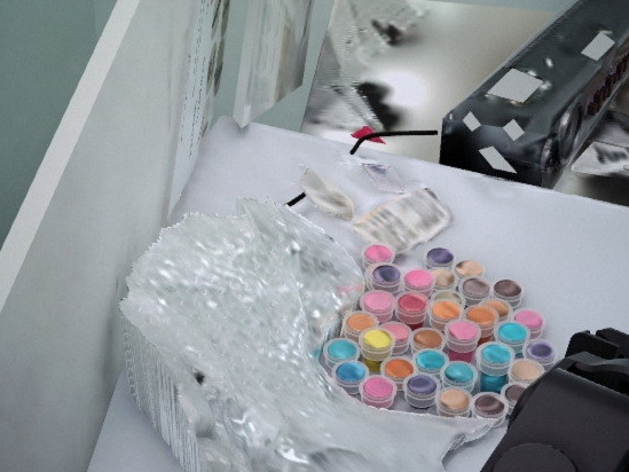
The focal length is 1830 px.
0.6 m — is the small paint pot @ (454, 309) closer than that to the camera? Answer yes or no.
No.
I want to know how far the clear bubble wrap bag @ (244, 352) is from the spot at pixel (346, 455).
Around 0.1 m.
In three-dimensional space, how far apart are the printed sheet @ (188, 139) and the small paint pot @ (454, 309)?
Around 0.3 m.
What is the depth value of the clear bubble wrap bag @ (244, 352)?
Around 1.2 m.
Tell me how far into the scene the black speaker @ (560, 77) sits, measured from the camera.
Around 1.5 m.
I'd like to know which is nearer the camera: the spot at pixel (405, 462) or the printed sheet @ (188, 139).
The spot at pixel (405, 462).
In this picture, how far from the camera is the spot at pixel (30, 61)?
Around 1.9 m.
If you measured straight from the spot at pixel (301, 168) to the black speaker @ (560, 77) with a ruler, what would you get?
Around 0.2 m.
